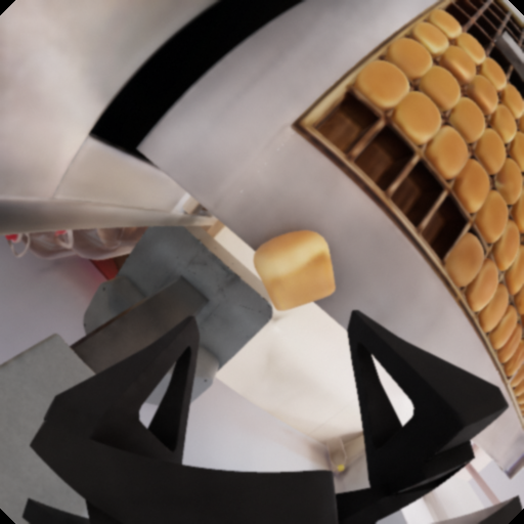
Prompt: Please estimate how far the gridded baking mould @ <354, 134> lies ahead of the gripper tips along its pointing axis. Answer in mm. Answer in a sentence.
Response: The approach depth from the fingertips to the gridded baking mould @ <354, 134> is about 181 millimeters.

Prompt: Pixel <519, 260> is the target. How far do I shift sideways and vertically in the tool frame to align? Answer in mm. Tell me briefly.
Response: It's 320 millimeters to the right and 12 millimeters down.

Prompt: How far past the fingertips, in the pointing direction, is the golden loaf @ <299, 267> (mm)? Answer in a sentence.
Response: The fingertips would come level with the golden loaf @ <299, 267> after a forward move of 62 millimeters.

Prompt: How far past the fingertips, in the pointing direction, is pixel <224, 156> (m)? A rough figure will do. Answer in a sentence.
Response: The remaining forward travel before the fingers are even with pixel <224, 156> is 0.14 meters.

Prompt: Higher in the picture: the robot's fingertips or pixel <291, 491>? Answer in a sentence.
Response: In the picture, the robot's fingertips appear higher than pixel <291, 491>.

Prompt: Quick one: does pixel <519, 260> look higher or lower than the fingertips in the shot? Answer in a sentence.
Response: Pixel <519, 260> is higher in the shot.

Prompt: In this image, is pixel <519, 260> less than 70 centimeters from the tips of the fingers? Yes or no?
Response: yes

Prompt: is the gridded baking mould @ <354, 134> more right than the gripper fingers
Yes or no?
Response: yes

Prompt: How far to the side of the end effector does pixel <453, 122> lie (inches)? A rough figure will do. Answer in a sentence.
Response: The arm's lateral step to align the jaws with pixel <453, 122> is 8 inches to the right.

